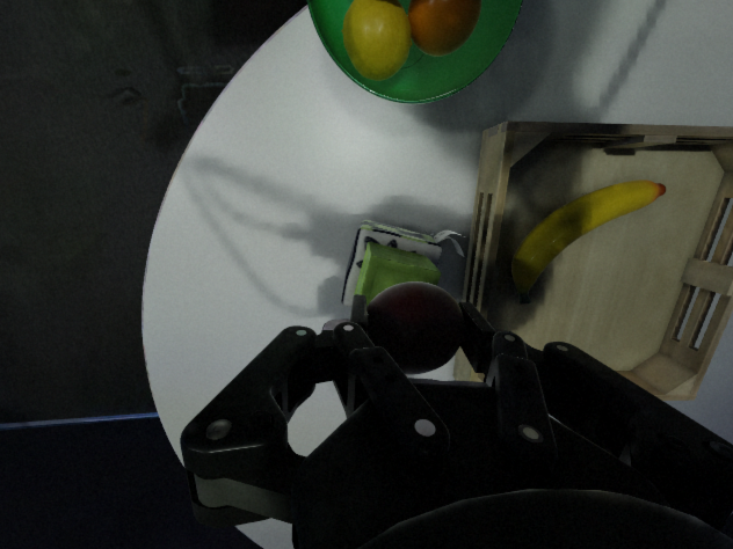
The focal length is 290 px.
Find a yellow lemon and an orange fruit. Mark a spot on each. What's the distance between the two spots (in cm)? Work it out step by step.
Yellow lemon: at (382, 41), depth ≈ 22.9 cm
Orange fruit: at (433, 24), depth ≈ 23.0 cm
Offset in the image plane ≈ 4.2 cm
Depth offset = 23.0 − 22.9 = 0.1 cm
Total distance = √(offset in the image plane² + depth offset²) = √(4.2² + 0.1²) = 4.2 cm
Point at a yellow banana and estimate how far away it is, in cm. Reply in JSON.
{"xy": [615, 196], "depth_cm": 29.1}
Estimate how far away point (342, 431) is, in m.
0.075
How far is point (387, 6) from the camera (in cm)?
22.2
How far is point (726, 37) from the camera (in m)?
0.286
